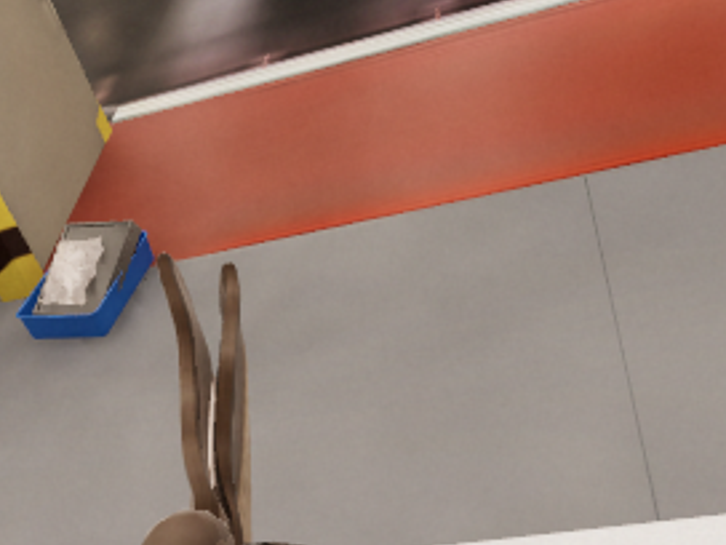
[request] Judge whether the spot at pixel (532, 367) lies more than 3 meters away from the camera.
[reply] No.
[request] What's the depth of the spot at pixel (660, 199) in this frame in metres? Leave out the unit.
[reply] 1.99
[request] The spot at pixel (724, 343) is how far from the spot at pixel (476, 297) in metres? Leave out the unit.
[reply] 0.41
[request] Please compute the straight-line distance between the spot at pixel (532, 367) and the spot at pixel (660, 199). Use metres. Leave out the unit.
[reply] 0.47
